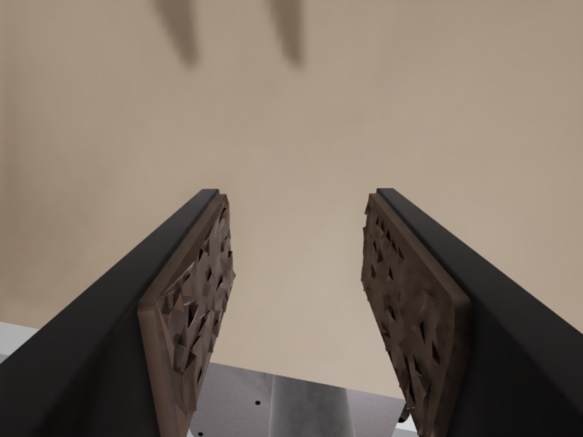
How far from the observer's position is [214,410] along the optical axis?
79.4 centimetres

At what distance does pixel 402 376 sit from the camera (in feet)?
0.174

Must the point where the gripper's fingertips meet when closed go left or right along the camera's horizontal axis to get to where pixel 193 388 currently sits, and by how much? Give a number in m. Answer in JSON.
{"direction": "left", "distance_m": 0.016}

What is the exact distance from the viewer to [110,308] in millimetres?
35

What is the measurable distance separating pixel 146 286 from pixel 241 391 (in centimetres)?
84.3

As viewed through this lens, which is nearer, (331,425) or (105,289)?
(105,289)

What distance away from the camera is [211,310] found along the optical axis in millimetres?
63

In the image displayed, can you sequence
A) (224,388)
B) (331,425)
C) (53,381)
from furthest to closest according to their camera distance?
(224,388), (331,425), (53,381)

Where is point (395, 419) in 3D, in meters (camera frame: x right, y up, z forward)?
(0.247, -0.479, 0.800)

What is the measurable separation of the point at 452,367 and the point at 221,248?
0.048m

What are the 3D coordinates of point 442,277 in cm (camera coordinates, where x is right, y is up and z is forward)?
(1.9, -0.7, 4.3)

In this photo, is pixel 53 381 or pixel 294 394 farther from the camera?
pixel 294 394

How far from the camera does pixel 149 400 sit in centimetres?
4.1

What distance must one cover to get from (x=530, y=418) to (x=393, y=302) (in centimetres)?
3.2

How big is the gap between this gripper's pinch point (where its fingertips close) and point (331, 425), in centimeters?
57.8

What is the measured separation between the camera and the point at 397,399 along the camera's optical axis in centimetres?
78.3

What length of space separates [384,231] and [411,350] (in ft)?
0.074

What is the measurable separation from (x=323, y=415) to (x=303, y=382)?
79mm

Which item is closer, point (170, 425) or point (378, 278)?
point (170, 425)

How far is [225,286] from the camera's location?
0.251 ft

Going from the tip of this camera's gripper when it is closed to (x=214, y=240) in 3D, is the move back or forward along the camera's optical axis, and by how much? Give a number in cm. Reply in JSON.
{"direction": "back", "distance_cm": 1.8}

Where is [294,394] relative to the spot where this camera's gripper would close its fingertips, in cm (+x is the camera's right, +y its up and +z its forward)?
(0.3, -31.6, 53.0)

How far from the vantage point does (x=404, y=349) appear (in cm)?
5.2

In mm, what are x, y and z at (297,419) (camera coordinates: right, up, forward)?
(11, -336, 559)

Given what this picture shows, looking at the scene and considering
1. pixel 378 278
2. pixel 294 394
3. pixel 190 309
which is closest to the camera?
pixel 190 309

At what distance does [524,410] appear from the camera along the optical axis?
0.096 ft
